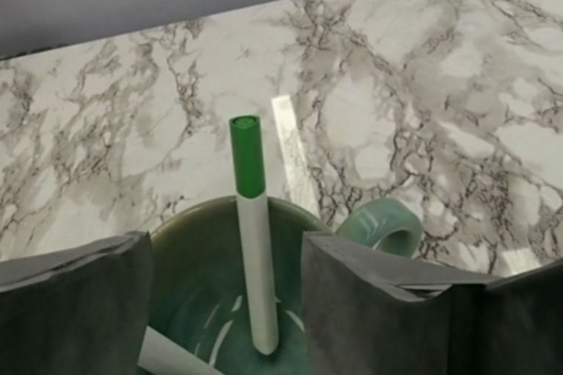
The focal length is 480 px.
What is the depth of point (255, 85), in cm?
40.7
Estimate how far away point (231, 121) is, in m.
0.181
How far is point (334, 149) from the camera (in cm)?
33.7
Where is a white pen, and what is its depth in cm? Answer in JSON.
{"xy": [193, 370], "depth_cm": 18.2}
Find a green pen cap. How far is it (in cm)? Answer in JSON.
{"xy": [245, 174], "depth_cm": 18.3}
